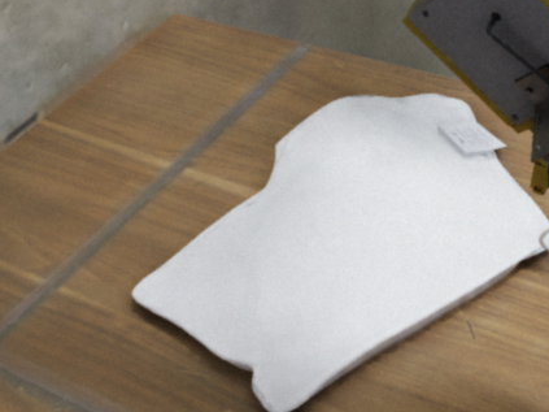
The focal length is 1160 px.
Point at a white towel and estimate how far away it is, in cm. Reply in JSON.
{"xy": [327, 255], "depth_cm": 93.0}
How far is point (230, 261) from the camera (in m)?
0.960
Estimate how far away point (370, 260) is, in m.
0.925
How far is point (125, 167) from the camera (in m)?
1.145
